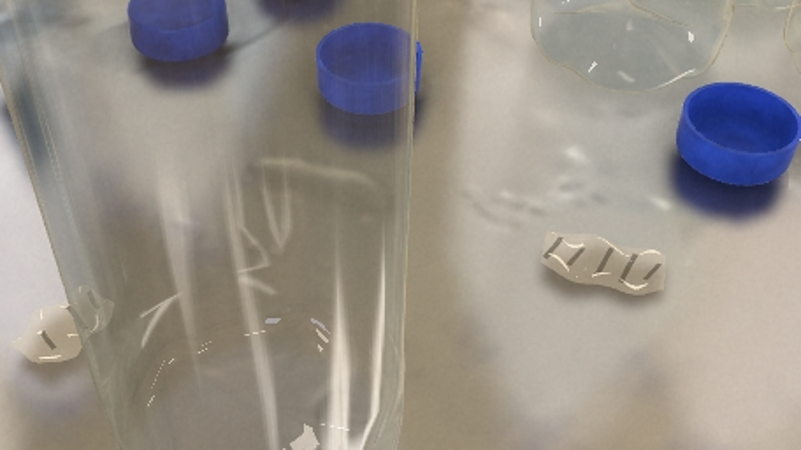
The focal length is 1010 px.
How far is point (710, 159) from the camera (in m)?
0.253
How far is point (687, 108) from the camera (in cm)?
26.0
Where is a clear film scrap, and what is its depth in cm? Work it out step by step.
Pixel: (636, 273)
Opposite edges: (543, 249), (665, 275)
Apparent span = sqrt((665 - 543)^2 + (275 - 249)^2) = 125 px
Actual span: about 2.8 cm
Depth = focal length * actual span / apparent span = 1010 * 2.8 / 125 = 22.6 cm
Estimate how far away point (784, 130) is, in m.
0.263
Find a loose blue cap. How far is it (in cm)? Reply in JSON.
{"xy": [714, 130], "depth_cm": 26.9}
